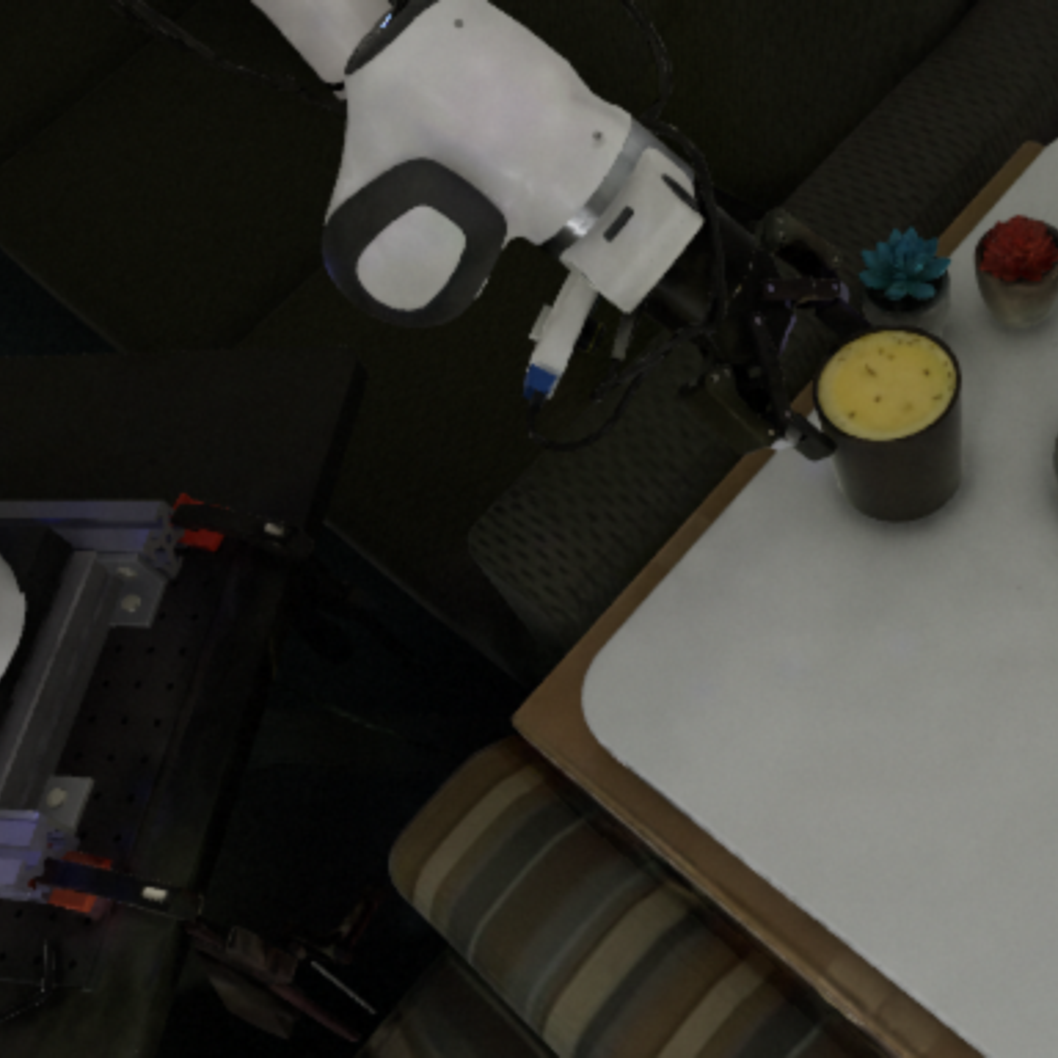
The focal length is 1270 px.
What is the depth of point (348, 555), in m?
1.785
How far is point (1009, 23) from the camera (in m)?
1.102
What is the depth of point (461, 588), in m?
1.183
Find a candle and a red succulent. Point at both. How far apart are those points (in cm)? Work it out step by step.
Candle: at (863, 384), depth ≈ 77.2 cm
Red succulent: at (1015, 274), depth ≈ 83.7 cm
Gap in the image plane ≈ 13.6 cm
Depth gap = 83.7 − 77.2 = 6.5 cm
Straight-line distance = √(gap in the image plane² + depth gap²) = √(13.6² + 6.5²) = 15.1 cm
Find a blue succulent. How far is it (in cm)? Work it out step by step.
Pixel: (918, 298)
Edges: (862, 271), (950, 286)
Size in pixels = √((950 − 862)² + (286 − 271)²) = 89 px
Actual size ≈ 5.9 cm
Depth = focal length × actual size ÷ size in pixels = 1270 × 5.9 ÷ 89 = 84.2 cm
